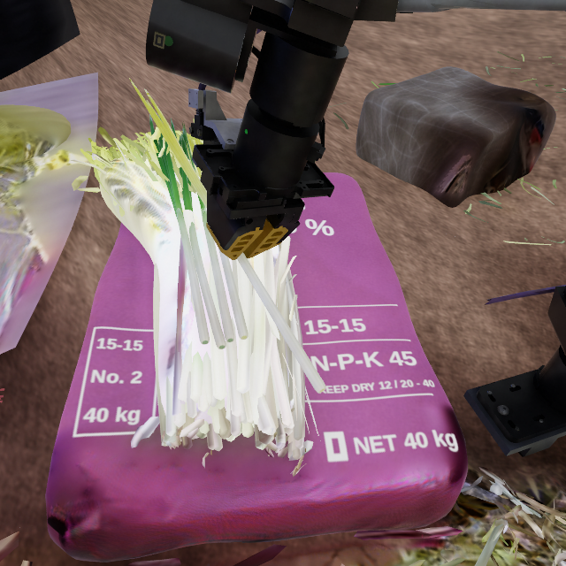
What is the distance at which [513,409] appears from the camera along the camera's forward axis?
55.0cm

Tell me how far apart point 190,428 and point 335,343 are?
0.196 metres

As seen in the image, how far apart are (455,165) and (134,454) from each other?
0.841 meters

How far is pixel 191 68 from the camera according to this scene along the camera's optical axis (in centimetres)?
31.9

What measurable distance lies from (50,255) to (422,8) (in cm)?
74.0

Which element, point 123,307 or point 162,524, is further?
point 123,307

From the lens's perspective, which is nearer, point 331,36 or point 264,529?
point 331,36

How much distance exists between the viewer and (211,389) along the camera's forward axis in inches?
17.03

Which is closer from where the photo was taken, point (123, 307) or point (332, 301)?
point (123, 307)

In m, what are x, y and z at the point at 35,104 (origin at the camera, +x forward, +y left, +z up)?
(1.241, 0.628, 0.452)

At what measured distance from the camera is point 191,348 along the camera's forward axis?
45.6 cm

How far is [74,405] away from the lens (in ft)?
1.513

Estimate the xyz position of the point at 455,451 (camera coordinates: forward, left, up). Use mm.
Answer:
(459, -162, -158)

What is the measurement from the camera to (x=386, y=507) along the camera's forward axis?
46.4cm

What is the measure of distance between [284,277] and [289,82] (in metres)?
0.240

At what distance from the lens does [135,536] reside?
43.2 cm

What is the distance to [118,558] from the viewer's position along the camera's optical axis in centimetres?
45.7

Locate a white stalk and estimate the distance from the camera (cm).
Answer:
[285, 332], 40.2 cm
